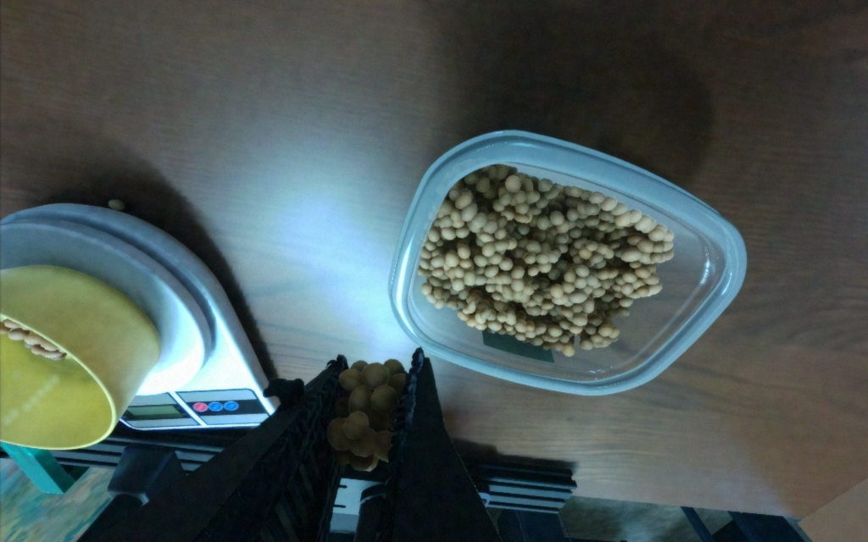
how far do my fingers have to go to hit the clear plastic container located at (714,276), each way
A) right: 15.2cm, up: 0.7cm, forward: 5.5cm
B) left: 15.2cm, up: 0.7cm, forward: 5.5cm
A) right: 15.2cm, up: 0.7cm, forward: 5.5cm

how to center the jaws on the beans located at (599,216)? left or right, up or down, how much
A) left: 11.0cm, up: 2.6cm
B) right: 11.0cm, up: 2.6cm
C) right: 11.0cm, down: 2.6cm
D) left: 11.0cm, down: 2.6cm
B) right: 11.0cm, up: 2.6cm

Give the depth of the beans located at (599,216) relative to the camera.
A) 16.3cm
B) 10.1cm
A) 16.3cm

